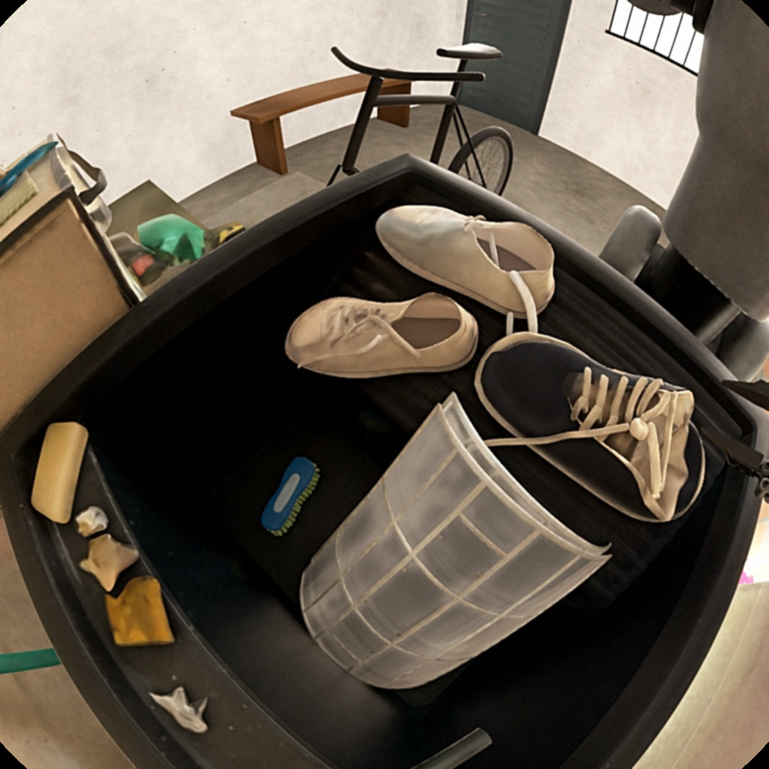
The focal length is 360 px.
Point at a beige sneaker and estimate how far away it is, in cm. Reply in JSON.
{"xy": [388, 331], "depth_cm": 31.7}
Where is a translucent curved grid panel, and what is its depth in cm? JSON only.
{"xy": [438, 525], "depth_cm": 27.5}
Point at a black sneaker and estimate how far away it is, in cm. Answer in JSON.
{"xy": [586, 431], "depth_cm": 24.8}
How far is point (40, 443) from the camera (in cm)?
22.7
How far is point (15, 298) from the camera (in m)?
0.175
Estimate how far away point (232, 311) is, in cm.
34.1
